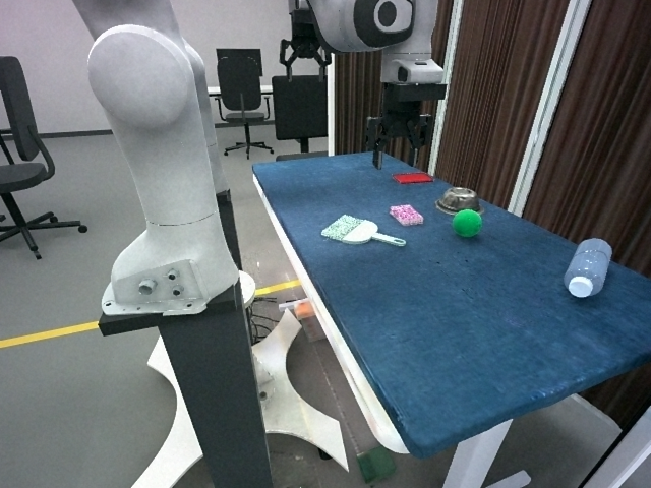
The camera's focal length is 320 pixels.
Query: From the camera, how far is the green box @ (380, 467)? In cm, please.
Result: Approximately 96.8 centimeters.
Query: Can you see whether the light green hand brush @ (345, 222) or the red flat case @ (424, 177) is farther from the camera?
Result: The red flat case.
Query: How far do you reckon the green box @ (380, 467) is from the light green hand brush @ (345, 222)? In cm, please.
Result: Approximately 74.8 centimeters.
Query: depth from camera for the clear plastic bottle @ (584, 265)
In cm, please.
Result: Approximately 56.9 centimeters.
Query: depth from camera for the green ball @ (470, 220)
In cm, please.
Result: Approximately 73.7 centimeters.
Query: Is the camera closer to the spot at (152, 4) than to the spot at (496, 271)? True or false?
Result: True.
Query: Tell me which of the spot at (404, 308) and the spot at (575, 165) sits nearer to the lens.
Result: The spot at (404, 308).
